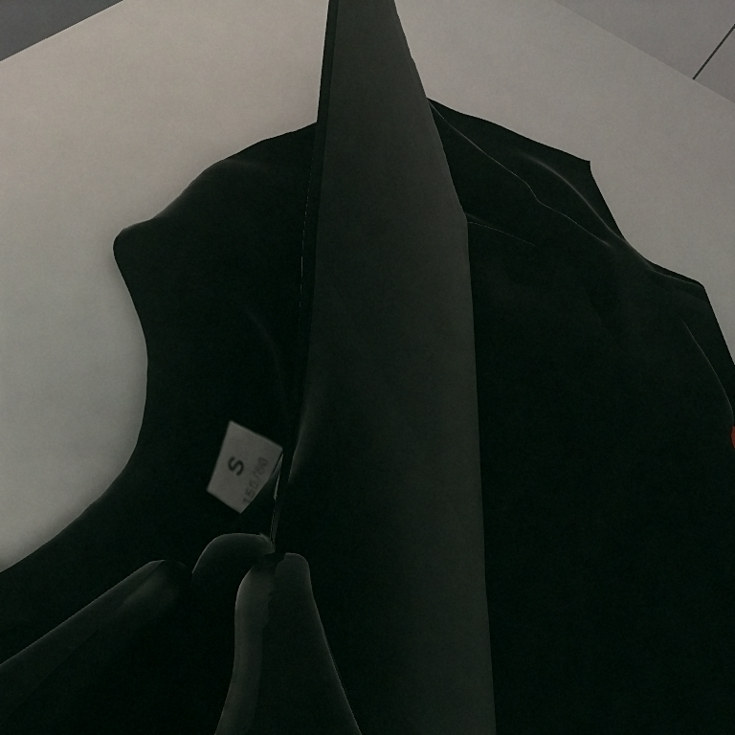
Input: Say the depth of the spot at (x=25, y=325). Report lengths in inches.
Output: It's about 8.4 inches away.
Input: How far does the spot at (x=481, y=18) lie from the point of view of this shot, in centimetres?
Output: About 51.3 centimetres.
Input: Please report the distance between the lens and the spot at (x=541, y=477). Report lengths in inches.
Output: The camera is 9.5 inches from the spot at (x=541, y=477).
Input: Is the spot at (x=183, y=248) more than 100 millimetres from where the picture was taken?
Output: yes
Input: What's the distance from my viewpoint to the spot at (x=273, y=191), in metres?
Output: Estimated at 0.288 metres.
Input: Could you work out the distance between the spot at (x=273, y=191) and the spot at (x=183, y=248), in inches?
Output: 2.6 inches or so.
